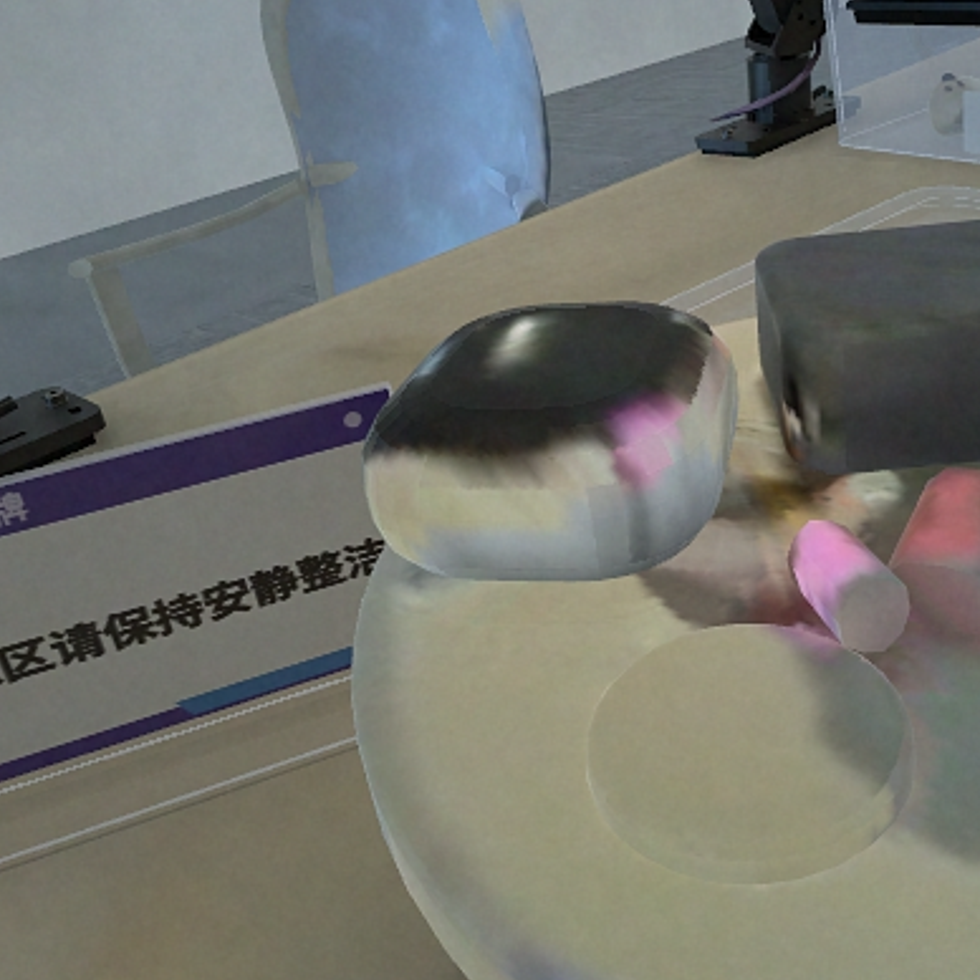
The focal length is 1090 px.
Input: Estimate the physical length of the small pink cylinder seen at (834, 561) from the picture.
Output: That's around 1.9 cm.
Input: Does a 3 cm opening suffice to grasp the computer mouse seen at (511, 448) across its width?
Output: No.
Input: If I drew a straight line from the computer mouse seen at (511, 448) to the small pink cylinder seen at (834, 561), how long would it be?
Output: That's roughly 4.4 cm.
